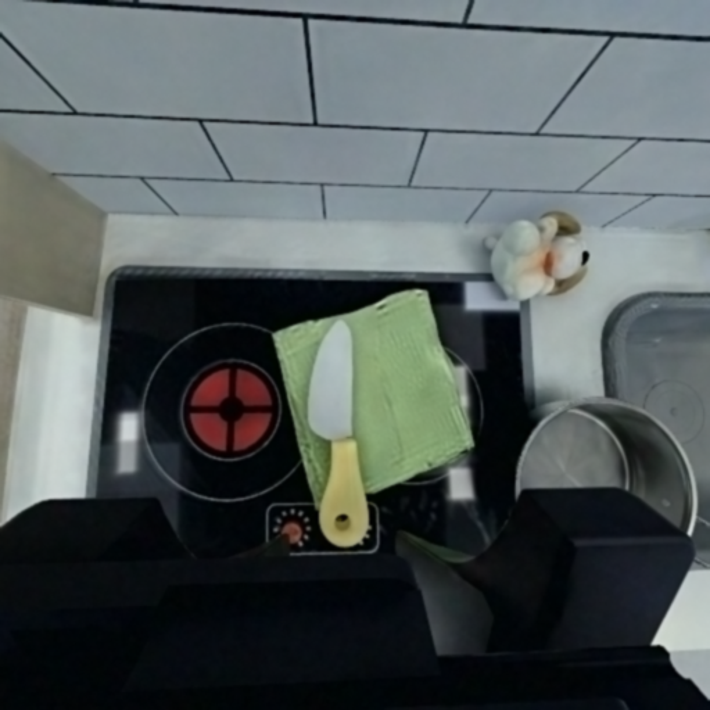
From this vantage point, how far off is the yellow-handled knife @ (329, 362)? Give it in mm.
170 mm
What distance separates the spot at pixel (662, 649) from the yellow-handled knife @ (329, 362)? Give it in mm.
149 mm
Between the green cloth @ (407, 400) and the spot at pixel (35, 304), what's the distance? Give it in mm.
210 mm
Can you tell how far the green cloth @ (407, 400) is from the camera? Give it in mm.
174 mm
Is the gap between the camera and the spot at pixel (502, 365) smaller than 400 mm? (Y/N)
Y
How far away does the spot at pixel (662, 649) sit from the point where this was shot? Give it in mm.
33 mm
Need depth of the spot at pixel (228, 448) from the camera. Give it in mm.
174 mm
